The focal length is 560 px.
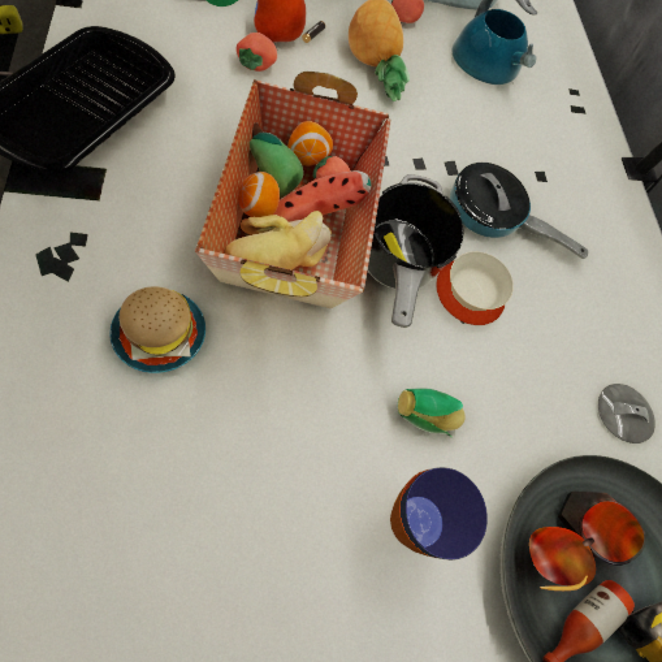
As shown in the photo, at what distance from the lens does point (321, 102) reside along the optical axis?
0.69 meters

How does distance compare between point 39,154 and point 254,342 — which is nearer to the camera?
point 254,342

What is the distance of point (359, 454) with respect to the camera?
0.62 meters

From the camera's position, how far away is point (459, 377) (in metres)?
0.68

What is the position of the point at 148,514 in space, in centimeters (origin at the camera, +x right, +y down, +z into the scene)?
(-17.3, 17.3, 56.2)

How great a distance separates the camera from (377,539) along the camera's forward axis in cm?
59.1

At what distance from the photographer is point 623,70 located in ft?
4.77

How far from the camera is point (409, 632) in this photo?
562 millimetres

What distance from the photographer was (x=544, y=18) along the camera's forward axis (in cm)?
101.7

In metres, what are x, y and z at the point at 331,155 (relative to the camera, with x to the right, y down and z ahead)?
(0.001, -0.239, 0.749)

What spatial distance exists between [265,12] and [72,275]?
48.0 centimetres

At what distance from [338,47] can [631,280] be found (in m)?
0.58

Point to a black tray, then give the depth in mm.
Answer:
[22, 111], 718 mm

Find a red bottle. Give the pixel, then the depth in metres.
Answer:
[584, 622], 0.557 metres

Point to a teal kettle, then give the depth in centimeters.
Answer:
[493, 44], 86.0 centimeters

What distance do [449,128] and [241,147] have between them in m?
0.36

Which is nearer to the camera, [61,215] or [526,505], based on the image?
[526,505]

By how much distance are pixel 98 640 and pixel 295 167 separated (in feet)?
1.72

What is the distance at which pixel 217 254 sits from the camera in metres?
0.57

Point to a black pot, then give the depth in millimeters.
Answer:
(422, 219), 732 millimeters

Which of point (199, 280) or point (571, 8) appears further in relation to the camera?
point (571, 8)
